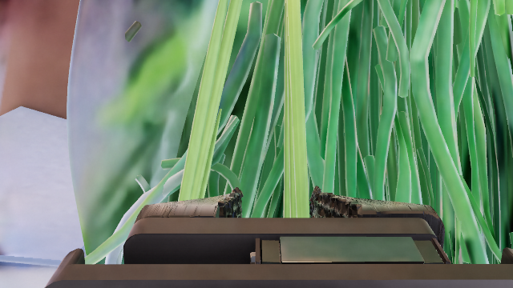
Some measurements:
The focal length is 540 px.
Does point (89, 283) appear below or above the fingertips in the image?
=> below
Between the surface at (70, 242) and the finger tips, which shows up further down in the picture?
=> the surface at (70, 242)
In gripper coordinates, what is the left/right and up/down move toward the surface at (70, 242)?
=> 7.0in to the left and 5.9in down
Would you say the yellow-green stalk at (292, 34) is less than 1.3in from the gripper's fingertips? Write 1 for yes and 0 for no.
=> 0
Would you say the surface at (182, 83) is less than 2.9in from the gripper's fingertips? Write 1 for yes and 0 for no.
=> 0
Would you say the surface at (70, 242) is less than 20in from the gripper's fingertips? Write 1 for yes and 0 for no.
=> 1
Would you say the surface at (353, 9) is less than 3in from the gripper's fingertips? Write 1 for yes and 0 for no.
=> 0
